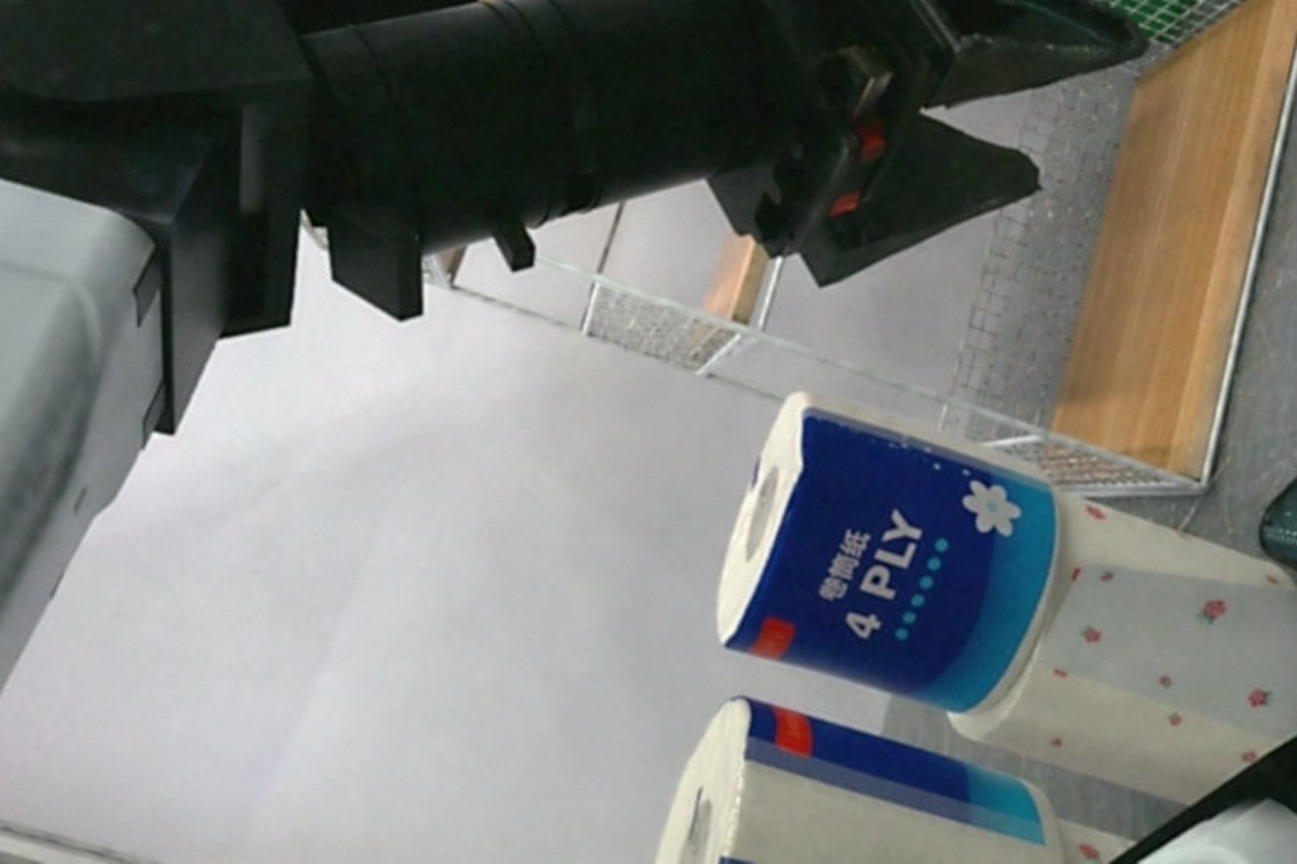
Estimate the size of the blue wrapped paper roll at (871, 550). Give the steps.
Real size ≈ 13.7 cm
Edges: (739, 509), (1049, 606)
Size in pixels = √((1049 − 739)² + (606 − 509)²) = 325 px
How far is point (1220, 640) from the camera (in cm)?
48.8
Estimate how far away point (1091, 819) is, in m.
0.629
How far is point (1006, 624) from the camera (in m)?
0.482
